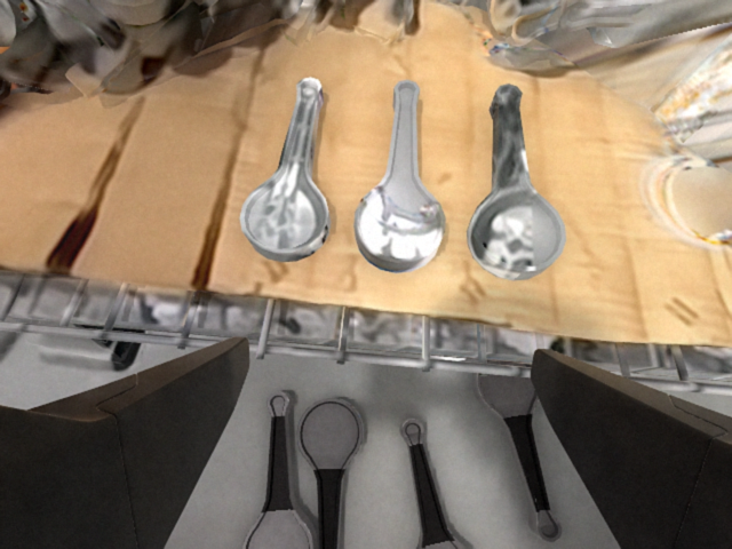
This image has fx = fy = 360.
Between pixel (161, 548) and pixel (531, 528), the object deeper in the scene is pixel (531, 528).
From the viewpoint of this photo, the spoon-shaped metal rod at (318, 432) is 30 cm away.
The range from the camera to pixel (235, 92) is 28 cm.
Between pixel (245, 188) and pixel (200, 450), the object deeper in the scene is pixel (245, 188).
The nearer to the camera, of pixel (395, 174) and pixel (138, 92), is pixel (395, 174).
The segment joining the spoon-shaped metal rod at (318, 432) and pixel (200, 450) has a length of 24 cm.
